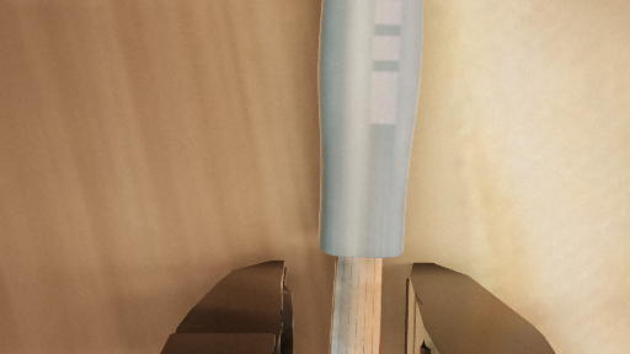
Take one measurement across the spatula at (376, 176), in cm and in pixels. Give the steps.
Physical size ≈ 1.4 cm
Edges: (320, 176), (408, 176)
Size in the image = 408 - 320 = 88 px
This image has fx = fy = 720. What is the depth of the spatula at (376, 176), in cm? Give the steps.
Depth = focal length × physical size / size in the image = 720 × 1.4 / 88 = 11.5 cm
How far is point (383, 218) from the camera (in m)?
0.115
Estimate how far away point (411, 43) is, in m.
0.109
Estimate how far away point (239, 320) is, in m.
0.105
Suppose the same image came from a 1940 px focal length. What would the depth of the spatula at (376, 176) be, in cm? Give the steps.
Depth = focal length × physical size / size in the image = 1940 × 1.4 / 88 = 30.9 cm
